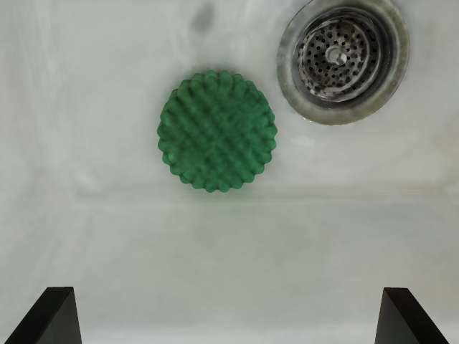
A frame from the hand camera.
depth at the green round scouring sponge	29.2 centimeters
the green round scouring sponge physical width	9.4 centimeters
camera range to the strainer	34.6 centimeters
